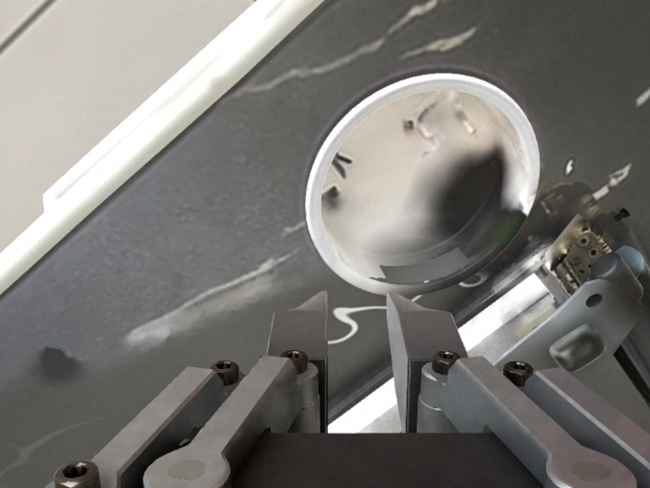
Of the spot at pixel column 117, row 449 and the spot at pixel column 546, row 242, the camera is closer to the spot at pixel column 117, row 449.
The estimated depth of the spot at pixel column 436, row 326 from the camera is 0.158 m.
Of the spot at pixel column 376, row 449 and the spot at pixel column 418, row 312, the one farther from the camera is the spot at pixel column 418, row 312.
In camera coordinates, the spot at pixel column 479, row 401 has a depth of 0.115 m.
The distance between the lens and the spot at pixel column 644, row 275 is 0.268 m.
The actual distance between the spot at pixel column 376, row 449 and the spot at pixel column 117, row 449 is close to 0.038 m.
